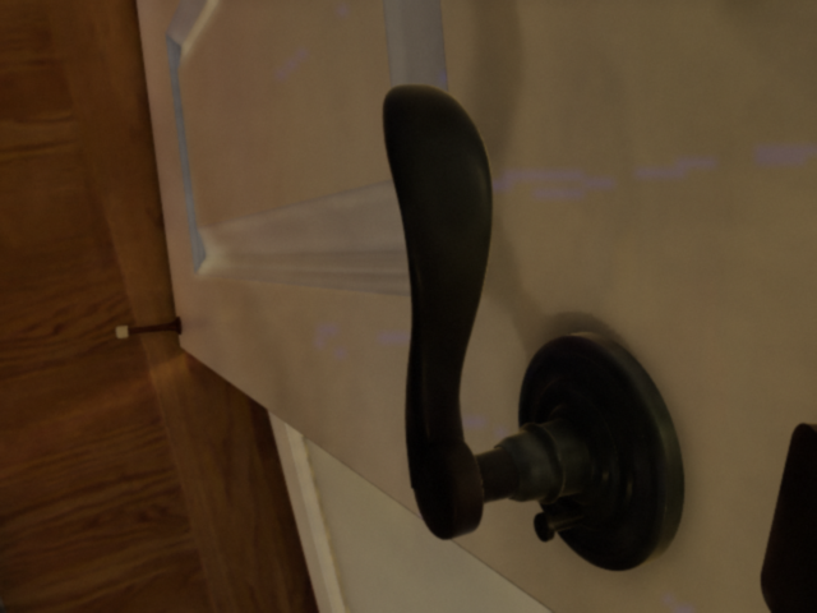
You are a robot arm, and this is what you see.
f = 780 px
Which way must you shift to be aligned with point <684, 1>: left or right? -> right
How far are you from point <495, 294>? Measure from the fingertips. -> 177 millimeters
Looking at the gripper, is point <617, 593> off to its left or its right? -> right
Tool tip moves 200 millimeters along its heading. Still short of point <684, 1> afterwards? -> nope
What depth would a depth sensor at the camera report for point <617, 593>? -> 222 millimeters
